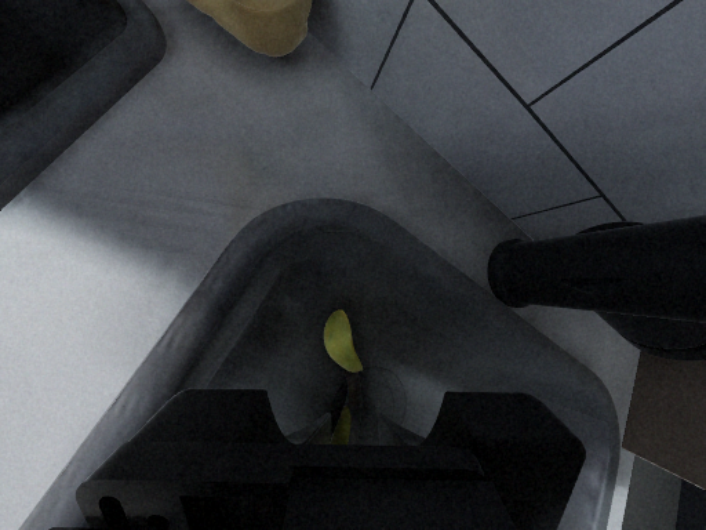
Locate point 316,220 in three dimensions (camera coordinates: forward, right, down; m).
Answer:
(0.075, -0.013, -0.016)

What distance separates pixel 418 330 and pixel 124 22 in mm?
199

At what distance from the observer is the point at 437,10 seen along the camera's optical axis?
0.062 metres

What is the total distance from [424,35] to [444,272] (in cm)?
8.4

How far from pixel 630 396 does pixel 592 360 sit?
51mm

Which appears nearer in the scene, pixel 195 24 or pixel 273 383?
pixel 195 24

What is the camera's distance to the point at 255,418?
4.1 cm

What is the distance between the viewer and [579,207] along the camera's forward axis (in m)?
0.092

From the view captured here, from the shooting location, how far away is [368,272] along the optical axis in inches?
4.65

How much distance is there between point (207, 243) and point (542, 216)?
150 mm

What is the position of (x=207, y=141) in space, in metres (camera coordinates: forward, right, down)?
(0.072, -0.050, -0.042)

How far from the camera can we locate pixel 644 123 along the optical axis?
61 mm

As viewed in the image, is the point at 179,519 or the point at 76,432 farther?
the point at 76,432

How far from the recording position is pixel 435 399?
0.169 m

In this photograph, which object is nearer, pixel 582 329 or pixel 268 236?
pixel 268 236

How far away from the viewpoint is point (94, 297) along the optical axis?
60 millimetres

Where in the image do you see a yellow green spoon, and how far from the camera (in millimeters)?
[344,428], 131 millimeters

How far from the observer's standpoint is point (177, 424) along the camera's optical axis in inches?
1.48
